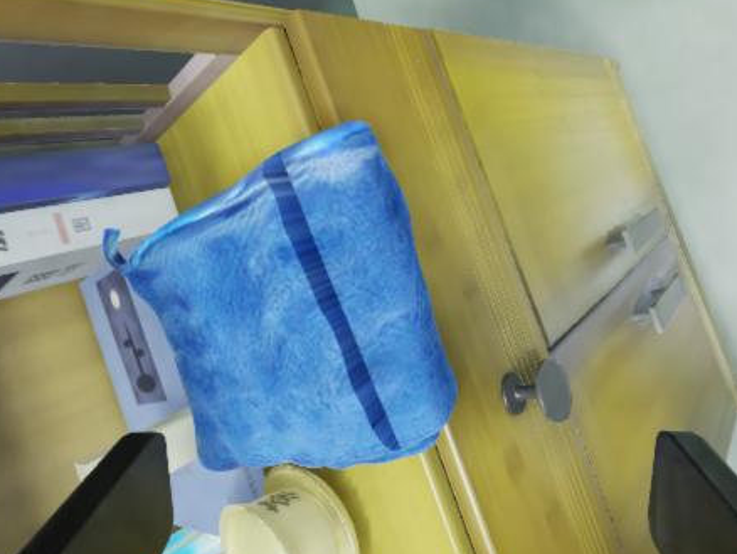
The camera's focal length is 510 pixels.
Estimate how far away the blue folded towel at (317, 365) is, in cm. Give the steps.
Actual size: about 15.8 cm
Opposite edges: (234, 183), (362, 464)
Apparent size = sqrt((362 - 234)^2 + (464 - 183)^2) = 309 px
Depth = focal length * actual size / apparent size = 510 * 15.8 / 309 = 26.1 cm
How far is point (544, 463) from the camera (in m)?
0.366
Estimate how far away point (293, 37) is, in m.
0.322
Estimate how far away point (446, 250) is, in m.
0.356
